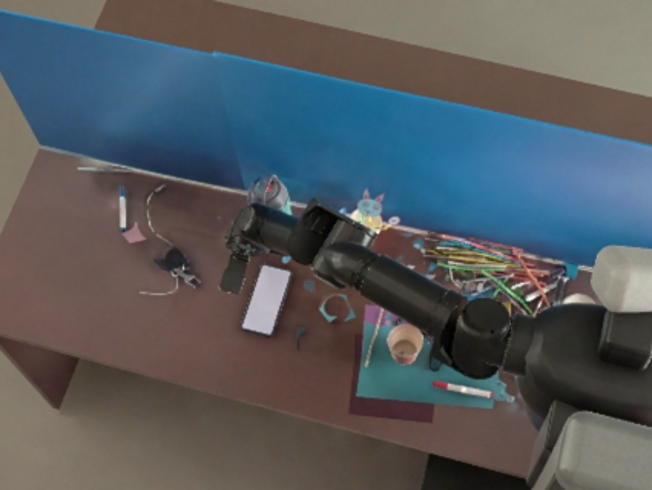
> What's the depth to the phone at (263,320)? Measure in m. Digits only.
2.59
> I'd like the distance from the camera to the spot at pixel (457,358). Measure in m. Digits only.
2.00
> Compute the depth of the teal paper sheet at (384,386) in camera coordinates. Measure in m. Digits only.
2.53
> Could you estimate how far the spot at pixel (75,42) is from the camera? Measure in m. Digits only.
2.30
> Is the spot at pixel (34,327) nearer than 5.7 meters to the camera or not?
Yes.
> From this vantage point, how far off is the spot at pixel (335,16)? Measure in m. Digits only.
3.80
